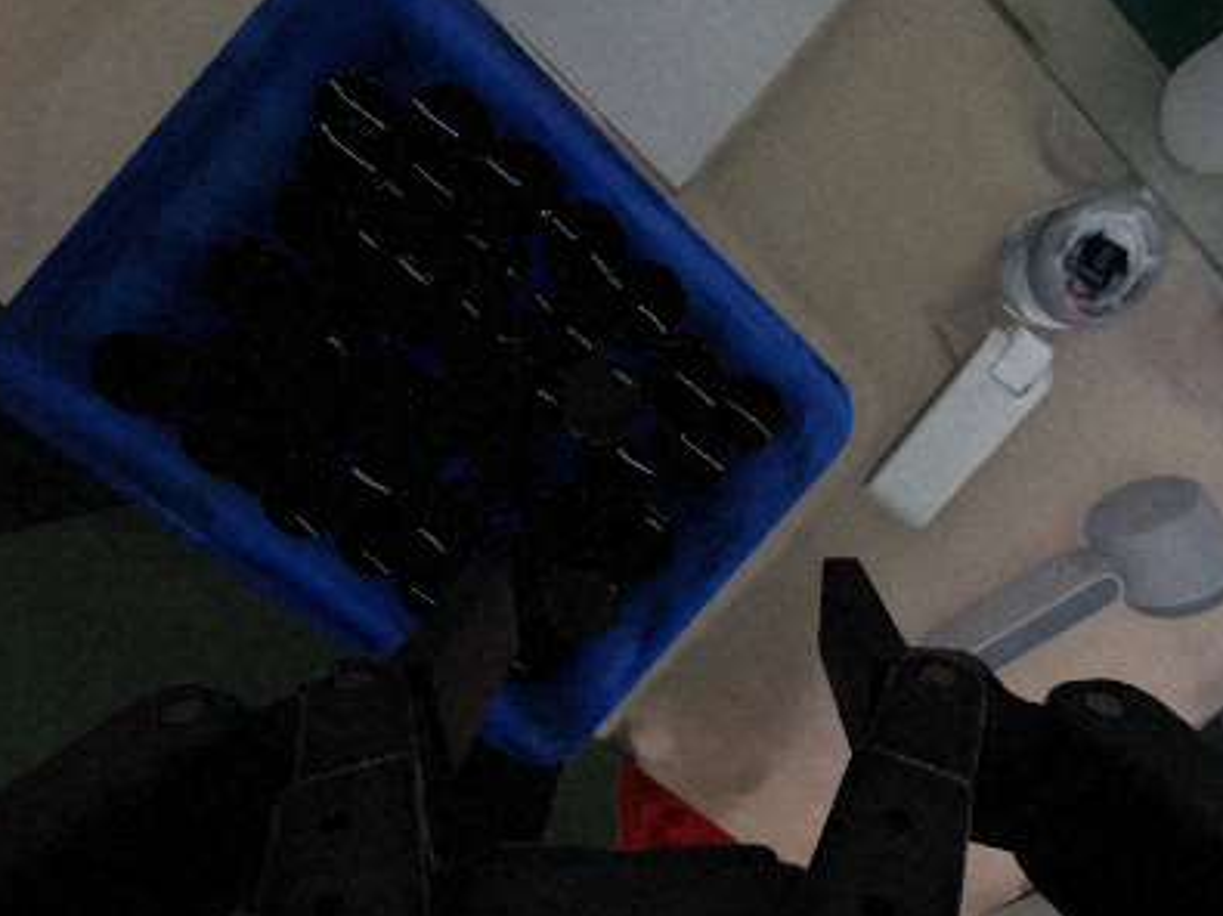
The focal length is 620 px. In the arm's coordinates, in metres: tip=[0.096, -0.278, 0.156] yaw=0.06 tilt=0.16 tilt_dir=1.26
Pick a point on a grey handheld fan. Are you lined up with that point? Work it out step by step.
Grey handheld fan: pixel (1140, 527)
Spot straight below the gripper: (667, 468)
Error right in the image ≈ 0.230 m
Error up in the image ≈ -0.029 m
Image right, in the arm's axes = (cos(yaw), sin(yaw)) = (cos(0.06), sin(0.06)) = (0.998, 0.060)
Image up, in the arm's axes = (-sin(yaw), cos(yaw)) = (-0.060, 0.998)
Move = error right * image right + error up * image up = 0.230 * (0.998, 0.060) + (-0.029) * (-0.060, 0.998) = (0.231, -0.015) m
Target = tip + move = (0.096, -0.278) + (0.231, -0.015) = (0.327, -0.293) m
Length of the move = sqrt(0.231^2 + (-0.015)^2) = 0.231 m
Lined up (within 0.02 m)? 0.231 >= 0.02, so no
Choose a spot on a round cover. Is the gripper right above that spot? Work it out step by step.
Round cover: pixel (596, 391)
Spot straight below the gripper: (667, 468)
Error right in the image ≈ -0.032 m
Error up in the image ≈ 0.036 m
Image right, in the arm's axes = (cos(yaw), sin(yaw)) = (cos(0.06), sin(0.06)) = (0.998, 0.060)
Image up, in the arm's axes = (-sin(yaw), cos(yaw)) = (-0.060, 0.998)
Move = error right * image right + error up * image up = -0.032 * (0.998, 0.060) + 0.036 * (-0.060, 0.998) = (-0.034, 0.034) m
Target = tip + move = (0.096, -0.278) + (-0.034, 0.034) = (0.062, -0.244) m
Length of the move = sqrt((-0.034)^2 + 0.034^2) = 0.048 m
Lined up (within 0.02 m)? 0.048 >= 0.02, so no
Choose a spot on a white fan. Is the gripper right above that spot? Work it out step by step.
White fan: pixel (1103, 276)
Spot straight below the gripper: (667, 468)
Error right in the image ≈ 0.195 m
Error up in the image ≈ 0.086 m
Image right, in the arm's axes = (cos(yaw), sin(yaw)) = (cos(0.06), sin(0.06)) = (0.998, 0.060)
Image up, in the arm's axes = (-sin(yaw), cos(yaw)) = (-0.060, 0.998)
Move = error right * image right + error up * image up = 0.195 * (0.998, 0.060) + 0.086 * (-0.060, 0.998) = (0.189, 0.098) m
Target = tip + move = (0.096, -0.278) + (0.189, 0.098) = (0.285, -0.180) m
Length of the move = sqrt(0.189^2 + 0.098^2) = 0.213 m
Lined up (within 0.02 m)? 0.213 >= 0.02, so no
